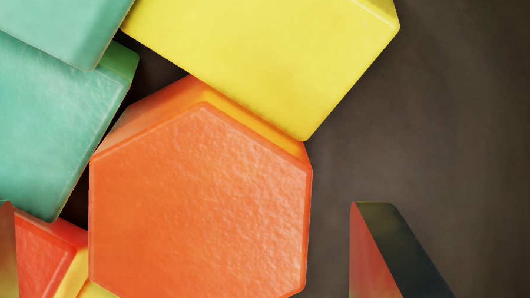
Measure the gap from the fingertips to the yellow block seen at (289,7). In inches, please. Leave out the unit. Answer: 1.7
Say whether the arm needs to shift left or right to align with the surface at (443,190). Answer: right
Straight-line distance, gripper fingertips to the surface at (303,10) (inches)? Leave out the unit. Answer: 1.7
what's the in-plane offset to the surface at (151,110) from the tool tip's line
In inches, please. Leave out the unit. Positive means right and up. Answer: [-0.3, 0.7]
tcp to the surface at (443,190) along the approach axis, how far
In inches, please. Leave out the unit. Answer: 1.6
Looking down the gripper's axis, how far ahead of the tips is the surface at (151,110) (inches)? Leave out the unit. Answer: 0.9
